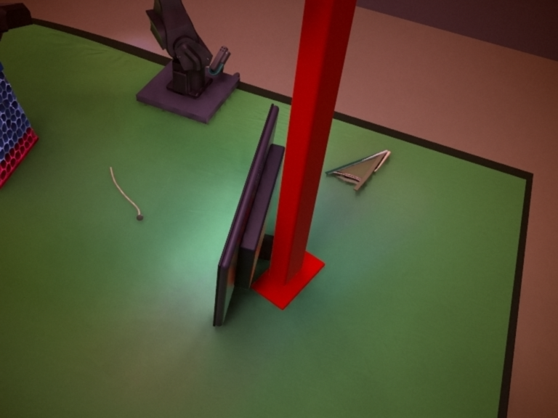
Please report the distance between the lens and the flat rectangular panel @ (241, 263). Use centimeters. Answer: 64.0 centimeters
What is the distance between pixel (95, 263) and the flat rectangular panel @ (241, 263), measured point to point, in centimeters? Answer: 22.6 centimeters
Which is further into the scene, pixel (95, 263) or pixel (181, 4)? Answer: pixel (181, 4)
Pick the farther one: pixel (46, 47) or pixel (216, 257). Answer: pixel (46, 47)
